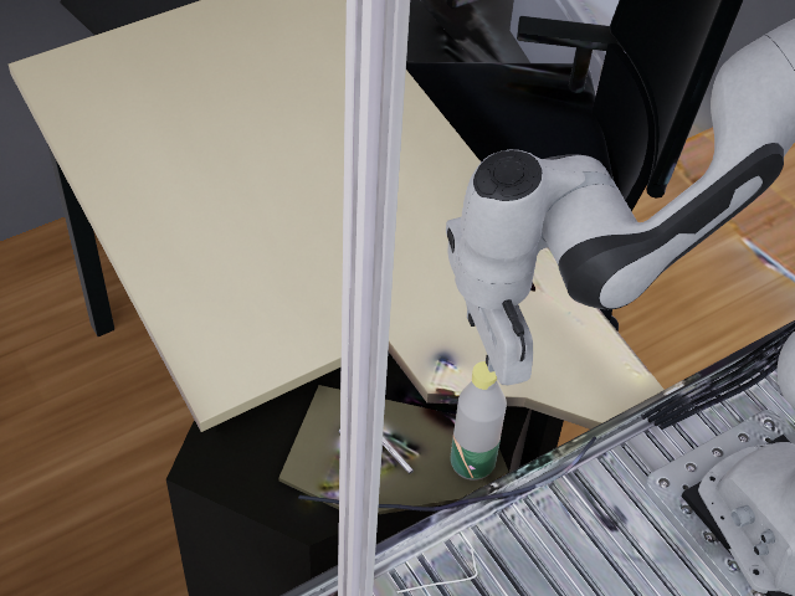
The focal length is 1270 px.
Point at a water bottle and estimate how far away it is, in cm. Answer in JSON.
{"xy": [476, 463], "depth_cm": 168.8}
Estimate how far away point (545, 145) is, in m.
2.43
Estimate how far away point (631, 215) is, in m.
1.34
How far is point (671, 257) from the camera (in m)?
1.32
